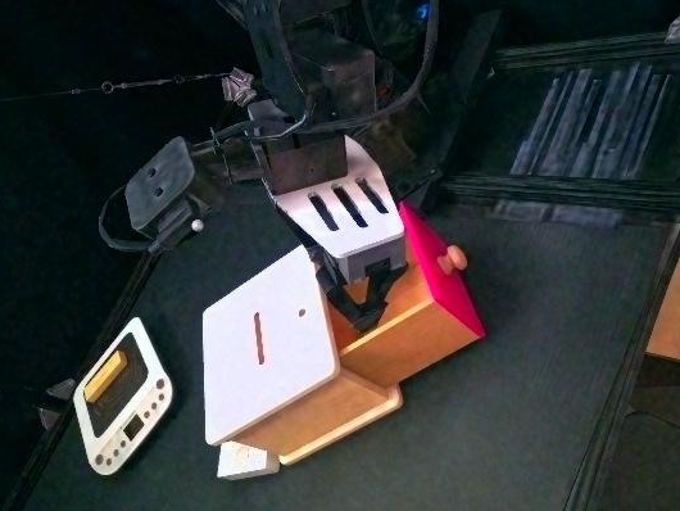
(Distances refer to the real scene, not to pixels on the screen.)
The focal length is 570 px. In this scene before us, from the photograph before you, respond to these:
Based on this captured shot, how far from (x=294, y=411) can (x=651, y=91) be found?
447mm

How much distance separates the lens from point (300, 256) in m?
0.562

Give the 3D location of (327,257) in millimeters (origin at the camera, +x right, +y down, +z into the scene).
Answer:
(-7, 1, 337)

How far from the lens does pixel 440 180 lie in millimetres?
618

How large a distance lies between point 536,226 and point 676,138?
0.142m

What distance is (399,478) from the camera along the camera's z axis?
1.684ft

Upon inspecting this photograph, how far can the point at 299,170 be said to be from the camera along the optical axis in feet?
1.075

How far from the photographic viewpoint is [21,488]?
2.824 ft

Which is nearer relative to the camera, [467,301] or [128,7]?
[467,301]

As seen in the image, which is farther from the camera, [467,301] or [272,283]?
[272,283]

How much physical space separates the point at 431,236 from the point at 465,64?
9.34 inches

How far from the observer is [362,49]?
11.23 inches

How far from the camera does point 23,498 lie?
869mm

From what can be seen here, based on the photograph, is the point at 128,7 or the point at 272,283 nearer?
the point at 272,283

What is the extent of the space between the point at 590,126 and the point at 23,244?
76.2 cm

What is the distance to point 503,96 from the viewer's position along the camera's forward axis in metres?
0.648

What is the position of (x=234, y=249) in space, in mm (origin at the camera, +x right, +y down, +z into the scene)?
(-153, -8, 839)
